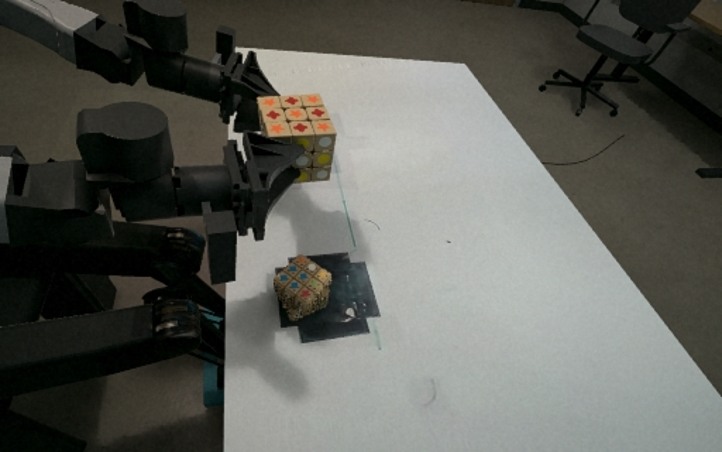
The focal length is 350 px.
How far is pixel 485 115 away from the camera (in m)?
1.020

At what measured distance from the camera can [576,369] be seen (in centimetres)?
56.3

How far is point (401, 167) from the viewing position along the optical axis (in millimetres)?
805

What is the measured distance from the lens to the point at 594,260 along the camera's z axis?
2.375 feet

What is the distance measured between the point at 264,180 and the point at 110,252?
59.4cm

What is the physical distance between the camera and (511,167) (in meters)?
0.879

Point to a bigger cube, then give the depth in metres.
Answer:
(292, 127), 0.461 metres

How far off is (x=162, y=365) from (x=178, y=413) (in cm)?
16.5

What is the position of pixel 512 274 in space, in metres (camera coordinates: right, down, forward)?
(0.283, 0.091, 0.663)

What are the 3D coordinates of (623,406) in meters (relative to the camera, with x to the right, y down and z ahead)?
(0.399, 0.273, 0.538)

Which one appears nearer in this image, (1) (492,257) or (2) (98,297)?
(1) (492,257)

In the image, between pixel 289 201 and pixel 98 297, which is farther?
pixel 98 297

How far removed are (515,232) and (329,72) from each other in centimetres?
67.3

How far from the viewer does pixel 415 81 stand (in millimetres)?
1076

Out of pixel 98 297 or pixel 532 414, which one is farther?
pixel 98 297

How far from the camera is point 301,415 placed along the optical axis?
0.454m

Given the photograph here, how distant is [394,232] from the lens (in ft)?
2.225

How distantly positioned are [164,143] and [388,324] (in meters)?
0.394
